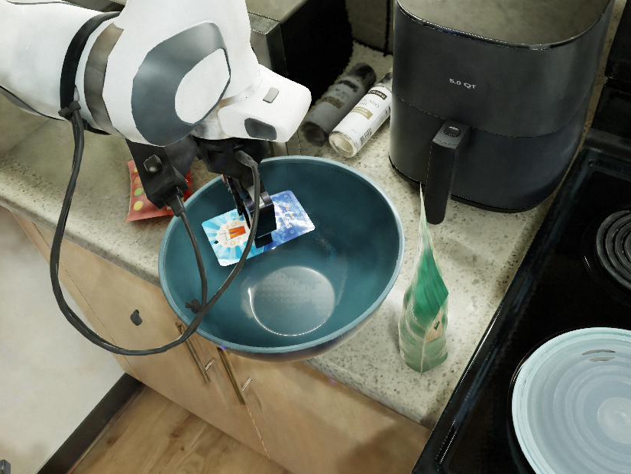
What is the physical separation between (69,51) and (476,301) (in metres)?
0.578

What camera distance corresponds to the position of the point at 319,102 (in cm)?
96.5

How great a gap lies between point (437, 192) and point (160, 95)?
46.6 centimetres

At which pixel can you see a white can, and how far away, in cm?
(367,112), 102.7 cm

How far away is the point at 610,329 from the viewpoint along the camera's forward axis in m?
0.721

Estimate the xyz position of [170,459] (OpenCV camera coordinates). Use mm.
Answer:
(-365, 561, 1658)

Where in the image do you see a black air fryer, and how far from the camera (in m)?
(466, 73), 0.777 m

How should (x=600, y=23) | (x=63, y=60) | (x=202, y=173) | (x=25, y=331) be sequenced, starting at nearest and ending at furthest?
(x=63, y=60) → (x=600, y=23) → (x=202, y=173) → (x=25, y=331)

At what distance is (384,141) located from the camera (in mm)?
1054

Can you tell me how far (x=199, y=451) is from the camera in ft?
5.453

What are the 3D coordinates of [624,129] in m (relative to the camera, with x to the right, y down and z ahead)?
(0.435, -0.151, 0.897)

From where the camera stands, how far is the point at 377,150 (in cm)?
104.3

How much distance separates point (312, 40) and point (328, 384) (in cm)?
48.7

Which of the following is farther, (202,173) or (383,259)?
(202,173)

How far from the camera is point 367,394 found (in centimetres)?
80.1

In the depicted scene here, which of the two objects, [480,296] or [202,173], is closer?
[480,296]

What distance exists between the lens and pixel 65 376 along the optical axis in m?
1.518

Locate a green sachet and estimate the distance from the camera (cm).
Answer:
(417, 310), 69.3 cm

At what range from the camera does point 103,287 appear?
1.226m

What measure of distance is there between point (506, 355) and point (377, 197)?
248mm
